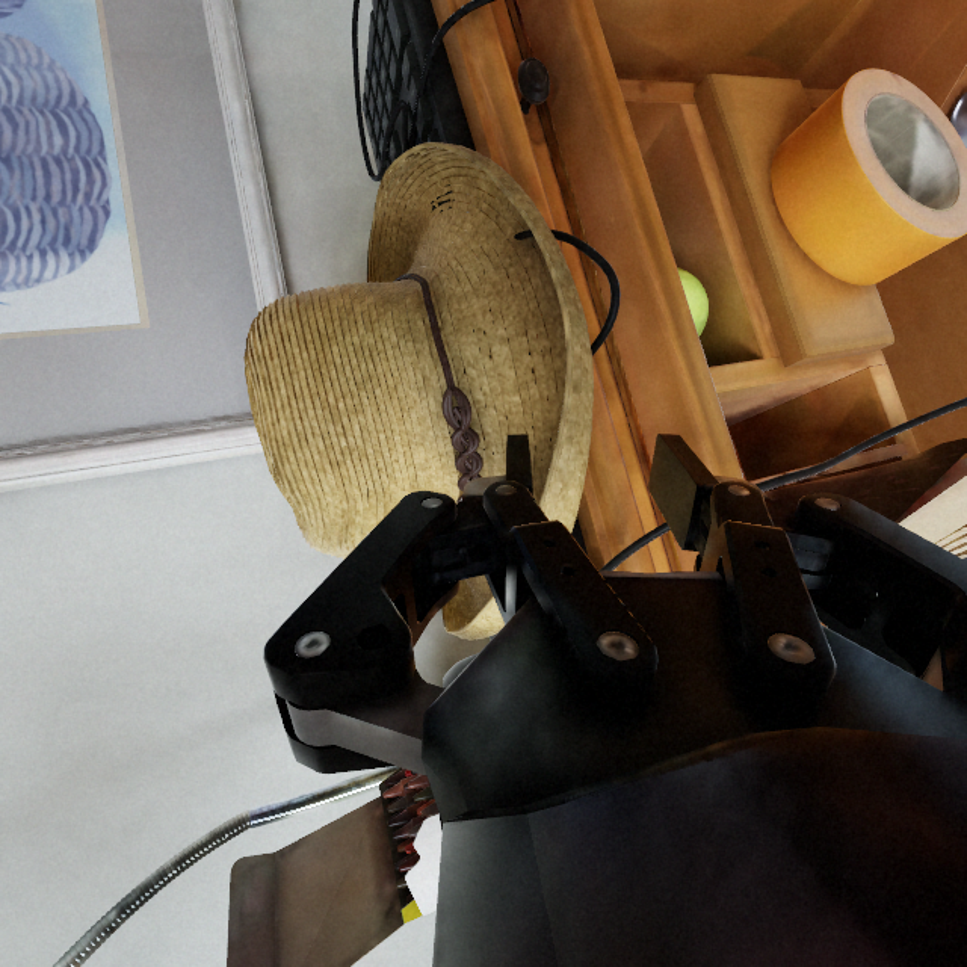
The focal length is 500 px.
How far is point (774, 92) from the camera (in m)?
0.35
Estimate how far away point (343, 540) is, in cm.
26.1
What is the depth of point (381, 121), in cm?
37.0
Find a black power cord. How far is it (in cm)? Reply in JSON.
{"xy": [913, 422], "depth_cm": 22.9}
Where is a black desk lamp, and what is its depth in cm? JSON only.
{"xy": [200, 849], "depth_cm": 29.8}
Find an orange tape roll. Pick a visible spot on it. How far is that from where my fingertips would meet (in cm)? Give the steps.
Where the fingertips would meet: at (588, 458), depth ≈ 17.1 cm
Orange tape roll: at (863, 224), depth ≈ 29.4 cm
Forward = object depth − fingertip depth = 29.4 − 17.1 = 12.3 cm
Right of the fingertips ≈ 18.9 cm
Down from the fingertips ≈ -14.5 cm
Distance = √(forward² + right² + down²) = √(12.3² + 18.9² + (-14.5)²) = 26.8 cm
